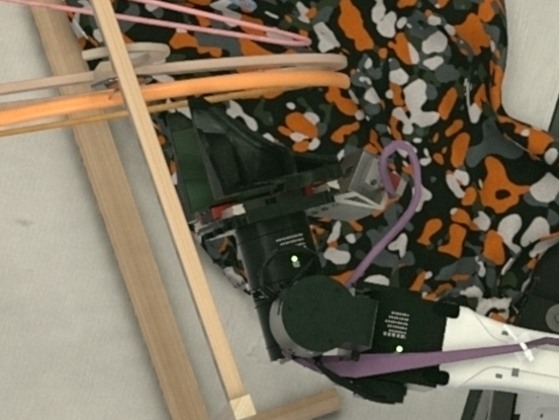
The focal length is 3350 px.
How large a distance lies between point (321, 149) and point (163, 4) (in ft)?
1.472

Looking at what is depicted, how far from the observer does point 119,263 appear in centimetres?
298.3

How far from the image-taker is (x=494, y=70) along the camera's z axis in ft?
9.798

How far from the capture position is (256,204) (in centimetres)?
254.8

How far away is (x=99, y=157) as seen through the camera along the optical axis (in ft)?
9.819

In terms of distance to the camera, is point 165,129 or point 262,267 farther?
point 165,129

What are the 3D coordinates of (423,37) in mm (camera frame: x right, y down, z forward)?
(130, -156, 3039)

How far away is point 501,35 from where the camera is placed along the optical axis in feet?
9.781

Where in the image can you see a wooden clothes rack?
(156, 322)

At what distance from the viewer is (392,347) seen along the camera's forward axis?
2.539 m

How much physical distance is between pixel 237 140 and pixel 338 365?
18.7 cm

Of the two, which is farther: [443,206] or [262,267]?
[443,206]

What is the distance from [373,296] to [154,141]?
0.793ft

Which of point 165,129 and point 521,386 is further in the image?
point 165,129

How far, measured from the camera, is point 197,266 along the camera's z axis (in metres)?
2.406

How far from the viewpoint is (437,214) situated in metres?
3.021

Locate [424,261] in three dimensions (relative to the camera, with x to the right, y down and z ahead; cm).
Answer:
(13.0, 4.6, 301.5)

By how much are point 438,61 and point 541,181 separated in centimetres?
14.4
